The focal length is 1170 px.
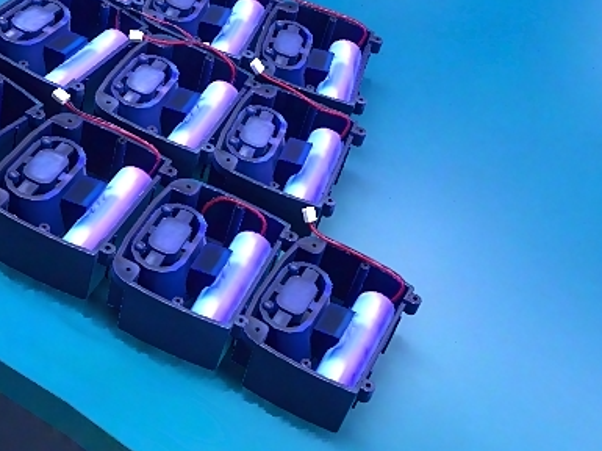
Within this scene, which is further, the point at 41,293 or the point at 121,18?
the point at 121,18

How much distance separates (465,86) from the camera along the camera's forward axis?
0.711 meters

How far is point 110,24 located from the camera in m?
0.625

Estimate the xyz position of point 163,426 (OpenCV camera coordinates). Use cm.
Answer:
(-5.6, 8.2, 47.7)

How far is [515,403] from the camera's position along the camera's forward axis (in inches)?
21.14

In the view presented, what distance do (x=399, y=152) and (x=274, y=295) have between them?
6.42 inches

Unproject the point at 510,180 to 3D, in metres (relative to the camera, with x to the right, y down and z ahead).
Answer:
(0.118, -0.025, 0.657)

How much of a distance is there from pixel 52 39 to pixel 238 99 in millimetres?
96

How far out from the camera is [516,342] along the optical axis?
0.566m

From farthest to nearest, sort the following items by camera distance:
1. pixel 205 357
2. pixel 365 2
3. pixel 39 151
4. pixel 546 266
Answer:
pixel 365 2, pixel 546 266, pixel 39 151, pixel 205 357

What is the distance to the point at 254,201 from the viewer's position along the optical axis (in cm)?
55.9

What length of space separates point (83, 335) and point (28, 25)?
0.175m

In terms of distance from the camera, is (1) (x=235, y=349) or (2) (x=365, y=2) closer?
(1) (x=235, y=349)

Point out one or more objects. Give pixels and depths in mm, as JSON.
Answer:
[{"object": "assembled speaker", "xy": [216, 254], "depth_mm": 518}]

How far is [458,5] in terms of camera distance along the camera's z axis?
0.775 metres

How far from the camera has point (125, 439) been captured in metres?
0.468

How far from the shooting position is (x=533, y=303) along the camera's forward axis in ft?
1.934

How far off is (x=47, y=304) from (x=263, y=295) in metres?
0.092
